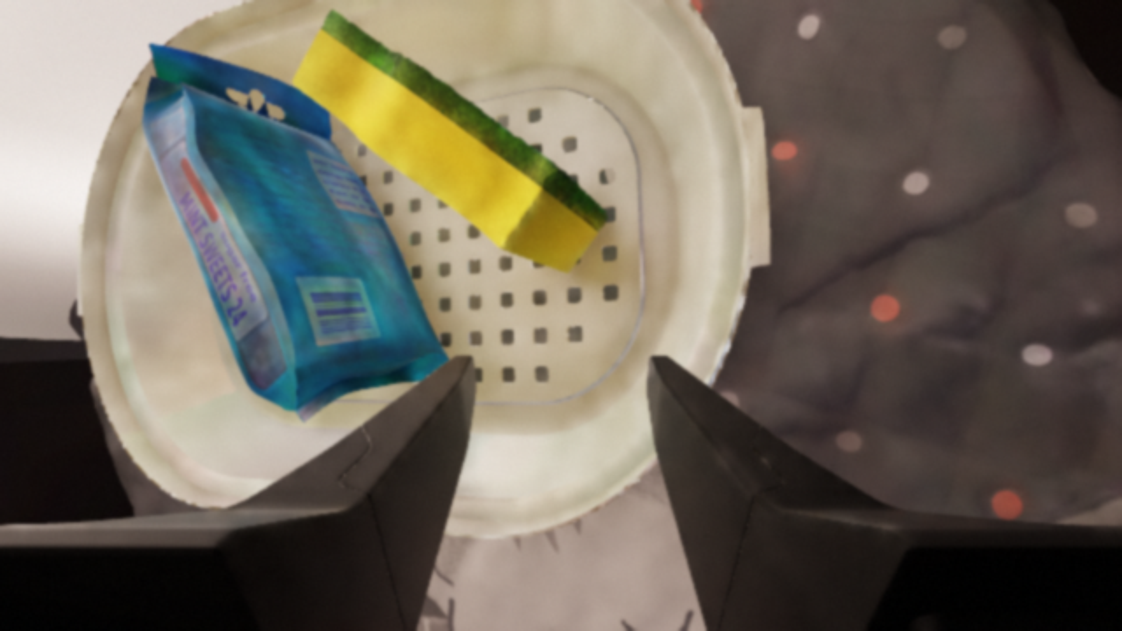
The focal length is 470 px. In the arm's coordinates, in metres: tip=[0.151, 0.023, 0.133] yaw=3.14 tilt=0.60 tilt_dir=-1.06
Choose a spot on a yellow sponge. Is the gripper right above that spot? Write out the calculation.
Yellow sponge: at (439, 148)
Where the gripper would land: (626, 356)
Error right in the picture ≈ -0.044 m
Error up in the picture ≈ 0.066 m
Picture right, in the arm's axes = (cos(yaw), sin(yaw)) = (cos(3.14), sin(3.14)) = (-1.000, 0.002)
Picture up, in the arm's axes = (-sin(yaw), cos(yaw)) = (-0.002, -1.000)
Move = error right * picture right + error up * picture up = -0.044 * (-1.000, 0.002) + 0.066 * (-0.002, -1.000) = (0.044, -0.066) m
Target = tip + move = (0.151, 0.023) + (0.044, -0.066) = (0.195, -0.043) m
Distance to move = sqrt(0.044^2 + (-0.066)^2) = 0.079 m
Lined up (within 0.02 m)? 0.079 >= 0.02, so no
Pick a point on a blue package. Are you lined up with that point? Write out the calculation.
Blue package: at (267, 277)
Where the gripper would land: (626, 356)
Error right in the picture ≈ -0.107 m
Error up in the picture ≈ 0.029 m
Picture right, in the arm's axes = (cos(yaw), sin(yaw)) = (cos(3.14), sin(3.14)) = (-1.000, 0.002)
Picture up, in the arm's axes = (-sin(yaw), cos(yaw)) = (-0.002, -1.000)
Move = error right * picture right + error up * picture up = -0.107 * (-1.000, 0.002) + 0.029 * (-0.002, -1.000) = (0.107, -0.029) m
Target = tip + move = (0.151, 0.023) + (0.107, -0.029) = (0.258, -0.006) m
Distance to move = sqrt(0.107^2 + (-0.029)^2) = 0.111 m
Lined up (within 0.02 m)? 0.111 >= 0.02, so no
